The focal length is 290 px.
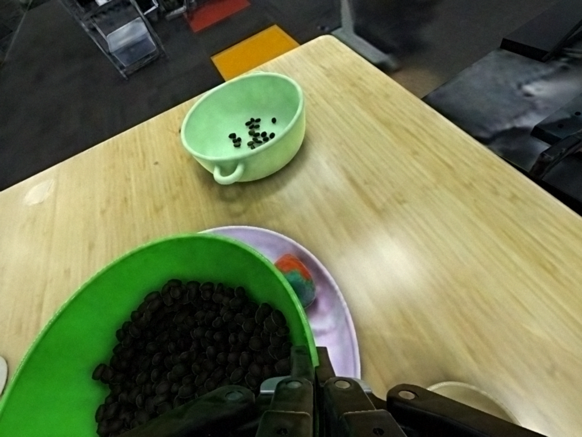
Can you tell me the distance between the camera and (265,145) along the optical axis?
297mm

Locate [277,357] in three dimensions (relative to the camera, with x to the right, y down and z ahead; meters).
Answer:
(-0.008, 0.077, 0.159)

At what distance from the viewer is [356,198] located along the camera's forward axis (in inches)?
11.80

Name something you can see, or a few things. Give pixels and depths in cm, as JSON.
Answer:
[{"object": "light green bowl", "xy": [258, 99], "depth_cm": 40.4}]

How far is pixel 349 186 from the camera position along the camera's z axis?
0.31 m

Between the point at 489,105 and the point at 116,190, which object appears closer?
the point at 489,105

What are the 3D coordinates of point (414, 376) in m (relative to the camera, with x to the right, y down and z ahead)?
(0.088, 0.113, 0.205)

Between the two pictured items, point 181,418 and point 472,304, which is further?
point 472,304

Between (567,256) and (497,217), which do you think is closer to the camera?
(567,256)

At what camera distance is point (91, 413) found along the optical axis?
0.547 feet

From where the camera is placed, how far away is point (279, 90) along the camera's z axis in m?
0.38

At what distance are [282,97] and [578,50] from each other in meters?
0.38

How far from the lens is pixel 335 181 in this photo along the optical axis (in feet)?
1.05

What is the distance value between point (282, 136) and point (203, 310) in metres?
0.19

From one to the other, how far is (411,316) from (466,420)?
16.5 centimetres

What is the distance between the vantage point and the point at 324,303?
246 mm

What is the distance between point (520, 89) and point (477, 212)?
22.4 cm

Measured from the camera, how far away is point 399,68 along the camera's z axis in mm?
1701
